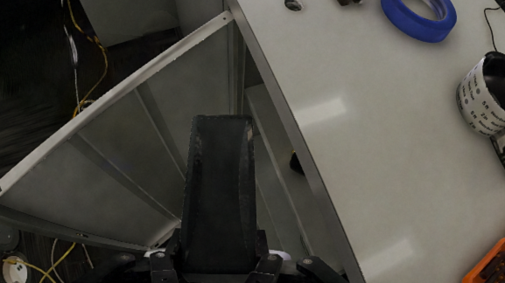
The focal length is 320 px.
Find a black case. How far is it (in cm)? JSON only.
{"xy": [226, 234], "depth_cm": 17.9}
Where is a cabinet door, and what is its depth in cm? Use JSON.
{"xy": [89, 187], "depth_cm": 48.2}
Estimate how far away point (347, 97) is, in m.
0.316
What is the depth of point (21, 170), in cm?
31.3
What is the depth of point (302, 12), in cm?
37.5
